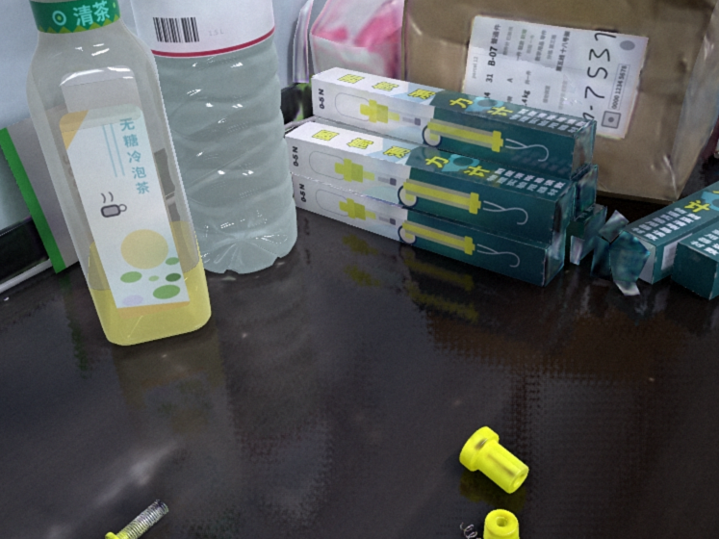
estimated depth of the yellow cylinder near <506, 534> - 347 mm
the spot at <706, 58> farther than the spot at <111, 397> by - 109 mm
the packed box near <472, 181> depth estimate - 521 mm
